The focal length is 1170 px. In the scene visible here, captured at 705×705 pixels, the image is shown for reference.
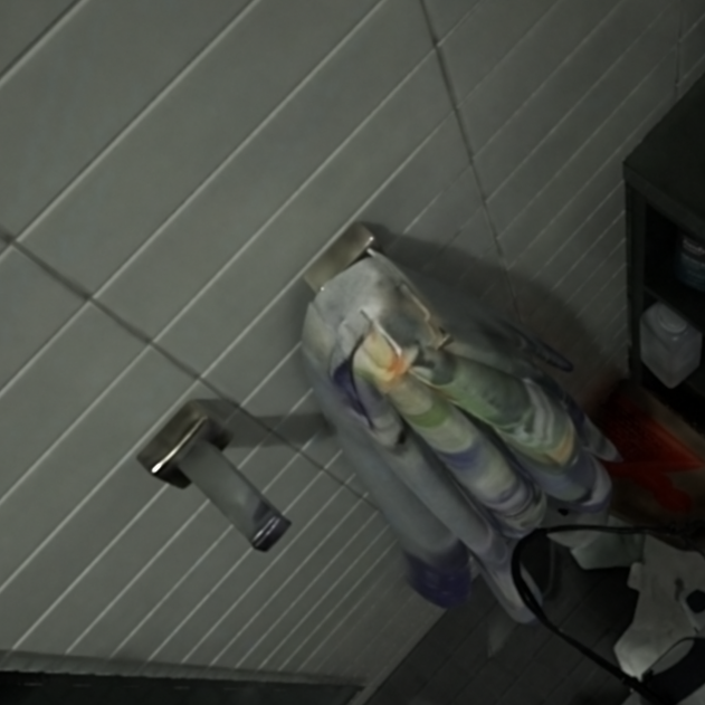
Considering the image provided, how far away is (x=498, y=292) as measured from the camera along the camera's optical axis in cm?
102.0

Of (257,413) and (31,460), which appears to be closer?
(31,460)

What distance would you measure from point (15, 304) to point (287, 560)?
1.941 feet

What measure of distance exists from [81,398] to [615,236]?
704 mm

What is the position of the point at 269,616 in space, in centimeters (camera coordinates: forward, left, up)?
(115.2, 8.0, -25.7)

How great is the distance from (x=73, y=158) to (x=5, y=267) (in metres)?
0.06

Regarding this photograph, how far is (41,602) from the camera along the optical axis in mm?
755

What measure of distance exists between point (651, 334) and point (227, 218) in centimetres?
83.9

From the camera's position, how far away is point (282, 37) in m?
0.54

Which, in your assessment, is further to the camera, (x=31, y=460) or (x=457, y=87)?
(x=457, y=87)

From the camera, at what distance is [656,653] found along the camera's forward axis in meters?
1.76

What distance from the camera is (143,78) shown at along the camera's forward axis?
493mm

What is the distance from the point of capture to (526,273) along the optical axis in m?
1.04

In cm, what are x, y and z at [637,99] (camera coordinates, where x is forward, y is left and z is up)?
(95.8, -23.8, 21.1)

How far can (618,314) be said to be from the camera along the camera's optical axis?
1422mm

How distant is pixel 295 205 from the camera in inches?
25.82
